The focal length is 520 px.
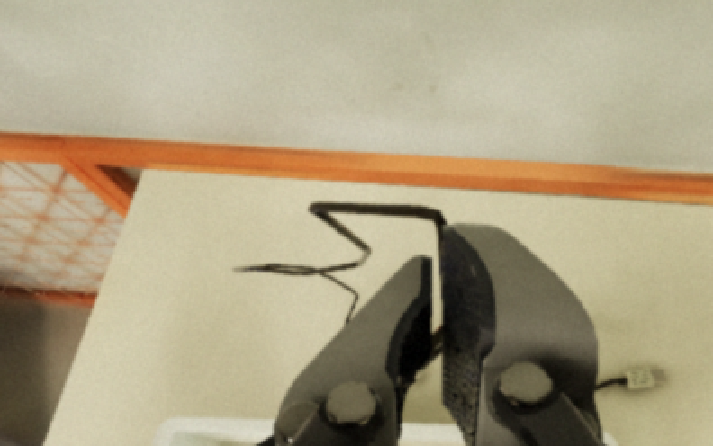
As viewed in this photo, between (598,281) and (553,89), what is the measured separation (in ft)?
0.689

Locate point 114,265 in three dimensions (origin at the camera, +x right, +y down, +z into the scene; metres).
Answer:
(-0.270, 0.049, 0.638)

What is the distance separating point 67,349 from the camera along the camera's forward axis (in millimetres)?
1437

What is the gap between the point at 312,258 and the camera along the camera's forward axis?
0.601 m

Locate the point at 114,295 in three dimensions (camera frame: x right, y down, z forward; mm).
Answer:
(-263, 82, 621)

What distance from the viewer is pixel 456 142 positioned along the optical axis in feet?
1.964

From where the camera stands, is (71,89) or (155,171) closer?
(71,89)

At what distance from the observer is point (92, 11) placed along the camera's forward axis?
51.4cm

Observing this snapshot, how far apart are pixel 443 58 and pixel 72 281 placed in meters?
1.254

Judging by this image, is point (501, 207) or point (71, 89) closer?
point (501, 207)

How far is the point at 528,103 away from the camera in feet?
1.691

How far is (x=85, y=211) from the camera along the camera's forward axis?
0.965 m

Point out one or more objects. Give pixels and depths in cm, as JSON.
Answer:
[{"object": "thin black cable", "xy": [377, 209], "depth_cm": 13.0}]

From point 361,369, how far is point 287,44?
45.4cm

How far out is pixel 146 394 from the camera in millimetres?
564

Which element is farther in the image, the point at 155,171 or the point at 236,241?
the point at 155,171

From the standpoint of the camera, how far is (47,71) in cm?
61.0

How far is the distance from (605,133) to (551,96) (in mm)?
89
